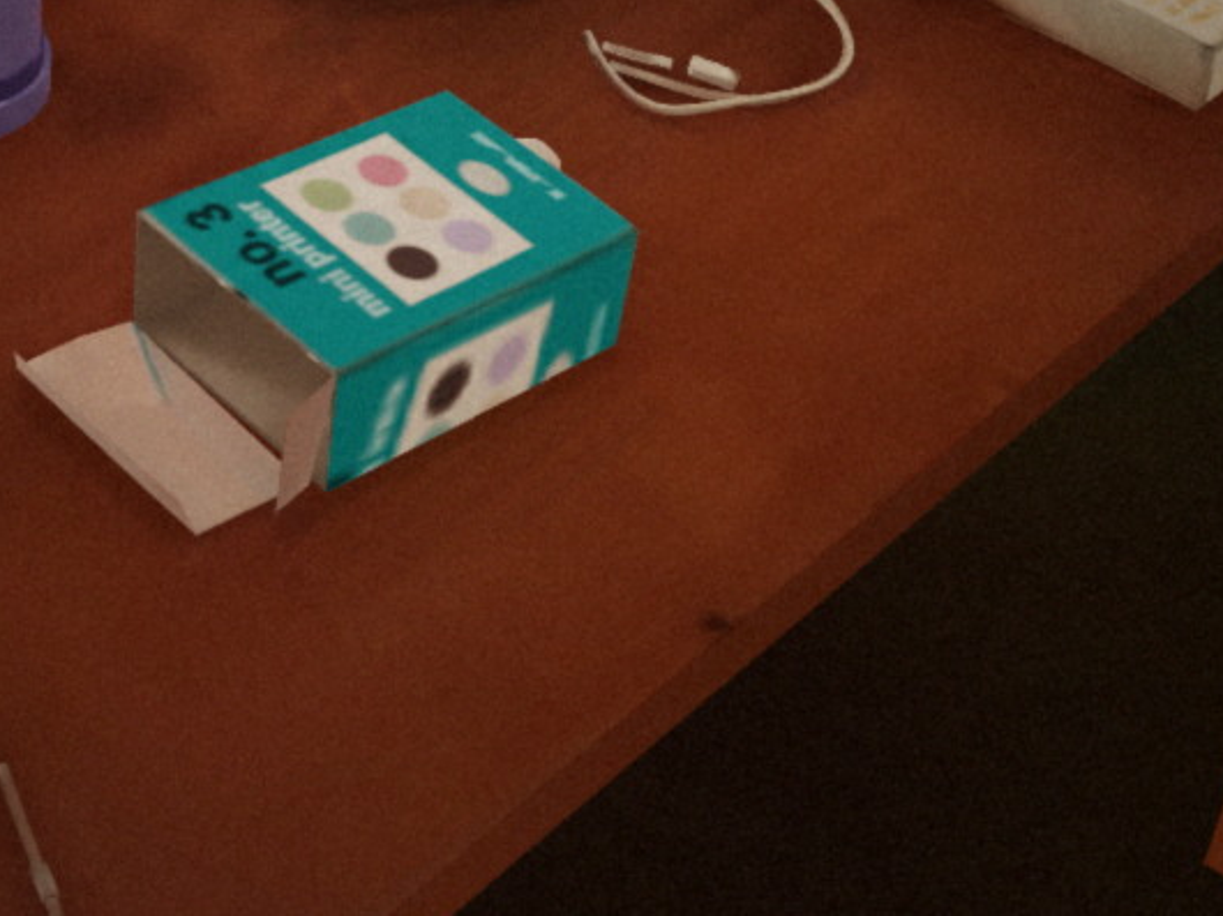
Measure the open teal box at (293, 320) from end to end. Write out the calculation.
Actual span ≈ 17.6 cm
Opposite edges: (82, 429), (571, 177)
Apparent span = sqrt((571 - 82)^2 + (429 - 177)^2) = 550 px
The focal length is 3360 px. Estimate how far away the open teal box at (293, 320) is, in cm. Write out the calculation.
Depth = focal length * actual span / apparent span = 3360 * 17.6 / 550 = 107.5 cm
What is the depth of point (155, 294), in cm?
106.6
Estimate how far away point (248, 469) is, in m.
1.020
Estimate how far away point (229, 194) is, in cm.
105.1
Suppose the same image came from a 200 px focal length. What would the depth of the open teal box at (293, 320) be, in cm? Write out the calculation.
Depth = focal length * actual span / apparent span = 200 * 17.6 / 550 = 6.4 cm
